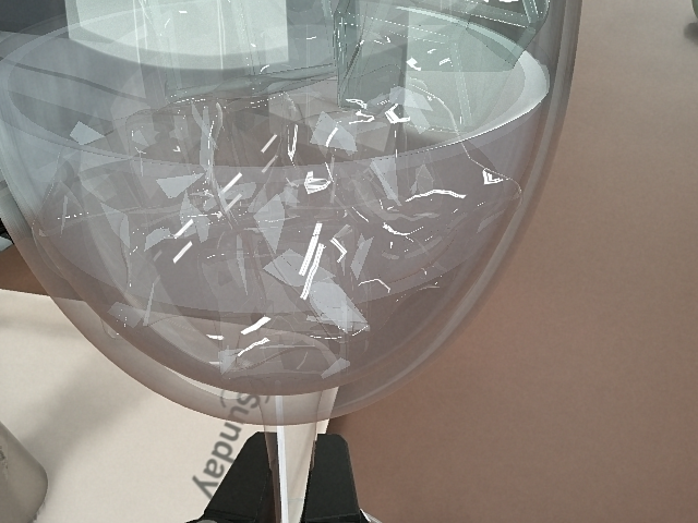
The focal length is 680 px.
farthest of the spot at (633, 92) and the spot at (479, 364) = The spot at (633, 92).
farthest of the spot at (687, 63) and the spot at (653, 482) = The spot at (687, 63).
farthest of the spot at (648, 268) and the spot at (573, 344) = The spot at (648, 268).
